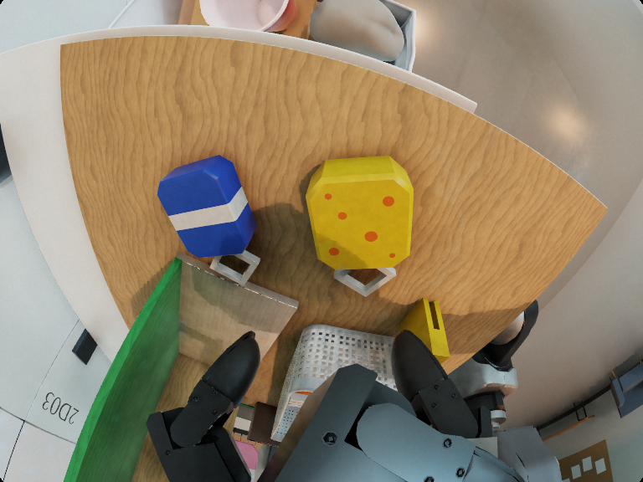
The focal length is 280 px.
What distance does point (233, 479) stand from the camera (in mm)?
62

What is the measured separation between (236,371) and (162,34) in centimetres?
16.3

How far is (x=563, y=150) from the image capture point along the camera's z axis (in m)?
0.739

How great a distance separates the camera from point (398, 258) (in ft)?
0.427

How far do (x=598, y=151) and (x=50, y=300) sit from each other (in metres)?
1.697

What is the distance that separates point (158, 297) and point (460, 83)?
0.933 m

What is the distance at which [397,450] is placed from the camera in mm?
35

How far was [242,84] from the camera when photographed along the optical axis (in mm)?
108

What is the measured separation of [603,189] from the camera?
0.782 m

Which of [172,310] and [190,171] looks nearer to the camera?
[190,171]

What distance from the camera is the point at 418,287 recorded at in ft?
0.576

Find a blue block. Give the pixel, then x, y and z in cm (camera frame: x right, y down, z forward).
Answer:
[216,209], at (-5.2, -1.5, 12.8)

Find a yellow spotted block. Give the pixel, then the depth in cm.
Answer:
(367,204), 11.4 cm

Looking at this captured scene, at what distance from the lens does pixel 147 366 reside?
15.7 cm

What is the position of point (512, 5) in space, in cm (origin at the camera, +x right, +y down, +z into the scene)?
(60.0, -73.9, 48.1)

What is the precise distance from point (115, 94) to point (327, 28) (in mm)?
179

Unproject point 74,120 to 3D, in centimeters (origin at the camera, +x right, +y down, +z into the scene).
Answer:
(-16.4, -8.0, 11.7)

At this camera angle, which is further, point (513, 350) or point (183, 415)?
point (513, 350)

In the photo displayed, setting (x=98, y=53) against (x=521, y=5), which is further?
(x=521, y=5)
